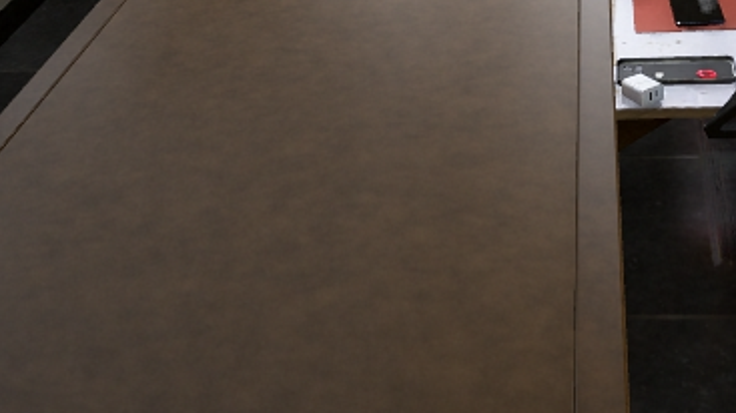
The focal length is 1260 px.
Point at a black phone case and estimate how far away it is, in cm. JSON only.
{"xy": [722, 63], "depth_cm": 189.9}
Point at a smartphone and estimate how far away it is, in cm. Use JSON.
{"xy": [692, 5], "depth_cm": 208.2}
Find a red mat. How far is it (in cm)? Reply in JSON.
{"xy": [654, 11], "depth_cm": 210.2}
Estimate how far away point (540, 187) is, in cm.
84.2
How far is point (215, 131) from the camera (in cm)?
97.5
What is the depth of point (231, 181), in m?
0.901
